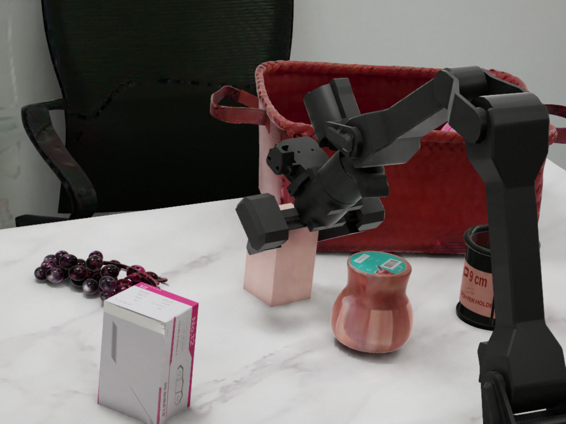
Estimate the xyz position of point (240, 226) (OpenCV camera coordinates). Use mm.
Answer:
(-56, 18, 2708)

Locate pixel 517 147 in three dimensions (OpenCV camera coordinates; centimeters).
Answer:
(23.2, -6.4, 206.6)

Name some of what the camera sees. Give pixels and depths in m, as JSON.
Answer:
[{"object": "terracotta-pink container", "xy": [368, 291], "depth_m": 2.363}, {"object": "dark purple grapes", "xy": [81, 269], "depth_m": 2.466}]

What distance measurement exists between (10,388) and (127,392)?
135mm

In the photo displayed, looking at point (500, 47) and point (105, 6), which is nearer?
point (105, 6)

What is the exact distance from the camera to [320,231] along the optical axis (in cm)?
251.0

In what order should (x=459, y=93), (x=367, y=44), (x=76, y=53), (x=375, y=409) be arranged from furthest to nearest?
(x=367, y=44), (x=76, y=53), (x=375, y=409), (x=459, y=93)

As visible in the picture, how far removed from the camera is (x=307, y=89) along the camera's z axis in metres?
2.804

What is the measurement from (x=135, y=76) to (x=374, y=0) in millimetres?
582

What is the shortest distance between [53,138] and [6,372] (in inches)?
34.58

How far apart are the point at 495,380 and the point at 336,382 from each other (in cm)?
29.4

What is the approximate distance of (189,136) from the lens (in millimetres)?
3364

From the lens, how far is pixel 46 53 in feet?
11.098

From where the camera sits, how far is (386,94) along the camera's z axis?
2824 mm

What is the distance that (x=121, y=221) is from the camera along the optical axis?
2.682 meters

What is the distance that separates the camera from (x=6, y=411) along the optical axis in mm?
2188

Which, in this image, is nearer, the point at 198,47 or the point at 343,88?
the point at 343,88

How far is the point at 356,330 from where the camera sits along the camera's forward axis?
93.33 inches
